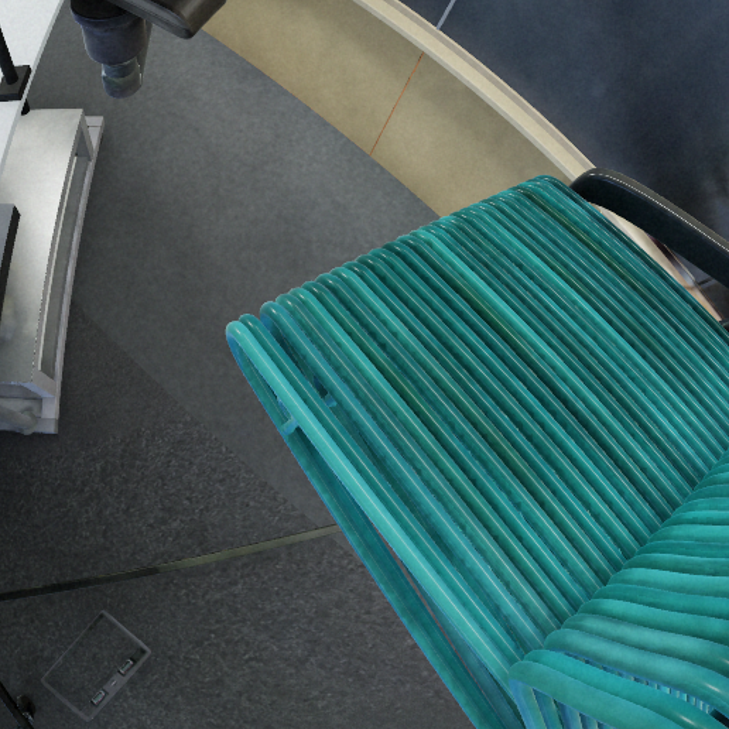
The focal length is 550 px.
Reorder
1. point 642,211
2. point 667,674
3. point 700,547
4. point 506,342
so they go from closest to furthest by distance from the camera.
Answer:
point 667,674, point 700,547, point 506,342, point 642,211

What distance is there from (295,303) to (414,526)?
5.02 inches

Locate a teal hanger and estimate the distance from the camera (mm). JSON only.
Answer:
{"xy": [519, 684], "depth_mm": 171}

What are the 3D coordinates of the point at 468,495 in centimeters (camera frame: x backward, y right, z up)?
(-22.7, 4.5, -5.5)

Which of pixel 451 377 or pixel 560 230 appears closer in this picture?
pixel 451 377

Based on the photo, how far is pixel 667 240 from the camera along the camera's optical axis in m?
0.36

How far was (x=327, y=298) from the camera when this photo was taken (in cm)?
28.1

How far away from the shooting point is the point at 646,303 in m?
0.29

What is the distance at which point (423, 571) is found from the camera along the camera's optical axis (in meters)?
0.21

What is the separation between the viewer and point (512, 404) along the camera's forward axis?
9.90 inches

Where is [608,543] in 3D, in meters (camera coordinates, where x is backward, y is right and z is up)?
(-0.216, 0.108, -0.077)

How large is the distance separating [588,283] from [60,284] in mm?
1570

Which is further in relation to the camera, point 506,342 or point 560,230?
point 560,230

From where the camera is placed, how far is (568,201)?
337 mm

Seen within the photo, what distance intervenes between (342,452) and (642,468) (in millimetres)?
144

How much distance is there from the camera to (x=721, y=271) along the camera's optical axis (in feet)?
1.13

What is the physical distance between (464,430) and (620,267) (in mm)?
155

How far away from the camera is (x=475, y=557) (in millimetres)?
212
